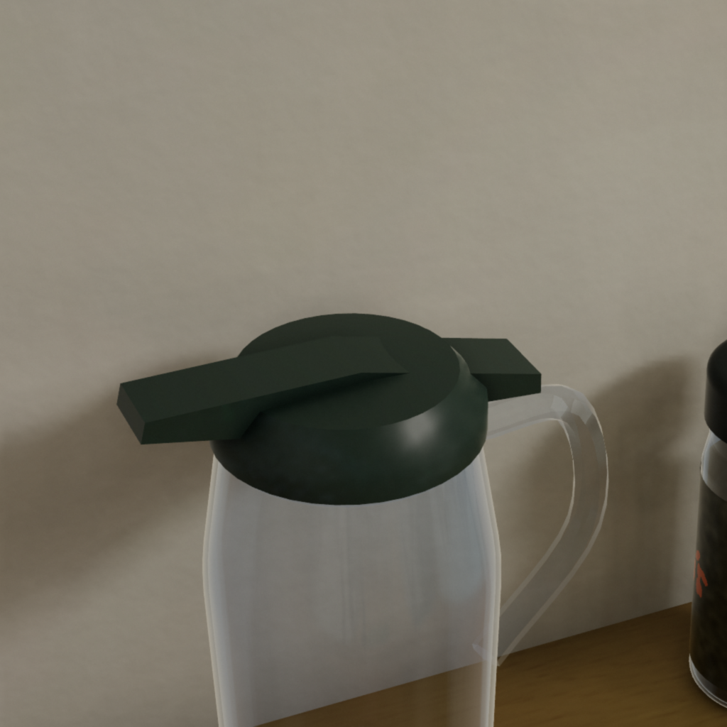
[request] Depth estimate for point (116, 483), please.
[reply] 79.7cm
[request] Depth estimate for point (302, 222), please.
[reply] 77.4cm
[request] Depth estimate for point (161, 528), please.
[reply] 81.6cm
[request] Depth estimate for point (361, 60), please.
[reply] 75.1cm
